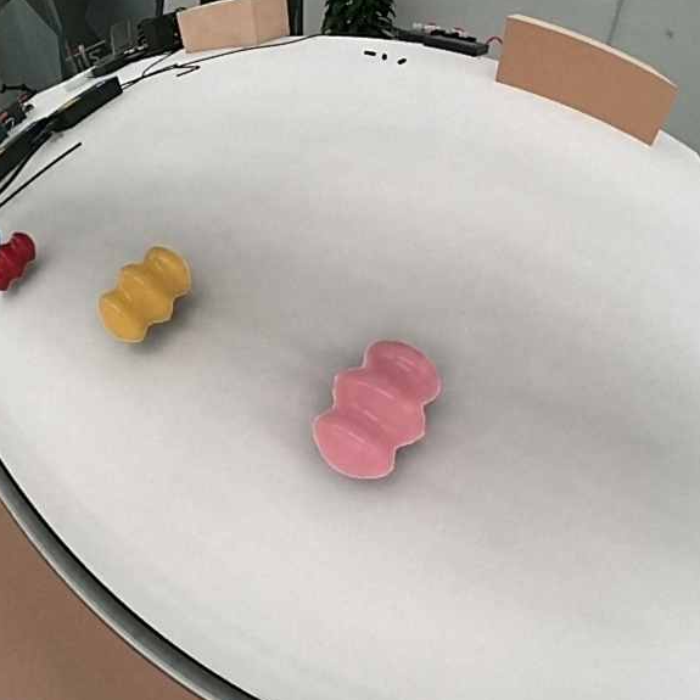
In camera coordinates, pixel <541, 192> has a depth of 17.2cm.
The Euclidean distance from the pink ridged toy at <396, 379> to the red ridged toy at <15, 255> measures 21.7cm.
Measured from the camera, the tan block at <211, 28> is 40.6cm away.
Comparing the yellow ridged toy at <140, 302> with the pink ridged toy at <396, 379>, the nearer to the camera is the pink ridged toy.
